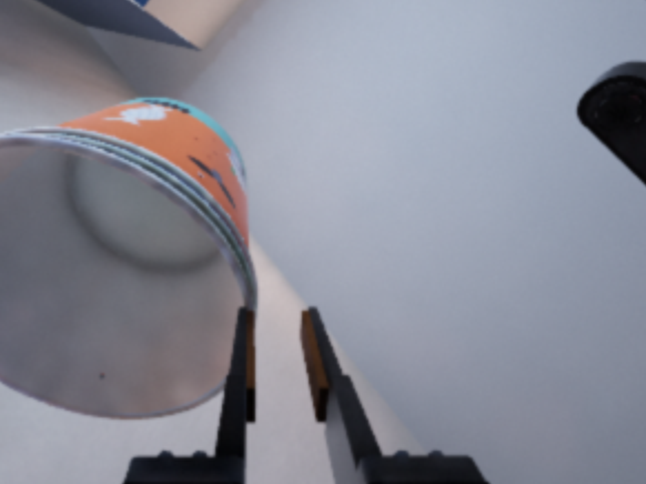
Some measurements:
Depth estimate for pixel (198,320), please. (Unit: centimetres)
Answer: About 24.8 centimetres from the camera.
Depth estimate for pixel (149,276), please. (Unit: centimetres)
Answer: About 28.8 centimetres from the camera.
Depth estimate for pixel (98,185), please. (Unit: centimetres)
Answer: About 25.3 centimetres from the camera.
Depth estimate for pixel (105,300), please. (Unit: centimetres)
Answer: About 25.3 centimetres from the camera.
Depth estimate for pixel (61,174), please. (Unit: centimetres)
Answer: About 23.6 centimetres from the camera.
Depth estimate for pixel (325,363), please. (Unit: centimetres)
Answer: About 13.6 centimetres from the camera.
